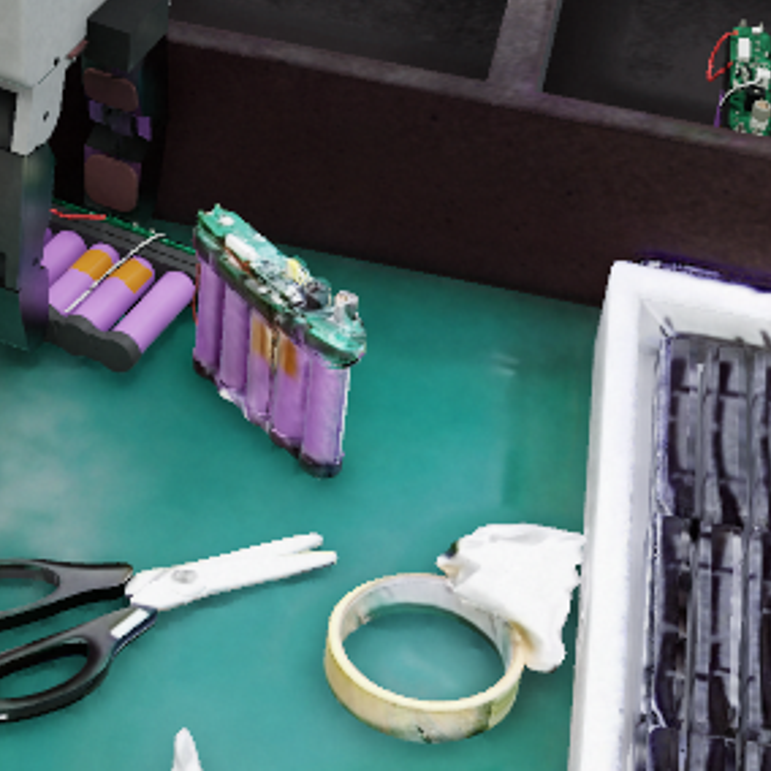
**Question:** Does the pale yellow tape roll near [348, 612] have a width larger than 6 inches?
**Answer:** No.

**Question:** The white cloth near [547, 557] and the black-handled scissors near [142, 617]: distance? Measure in inches. Number only.
**Answer:** 7.3

**Question:** Estimate the true distance between the pale yellow tape roll near [348, 612] and the purple battery pack near [259, 335]. Measure in inches. Number only.
**Answer:** 6.2

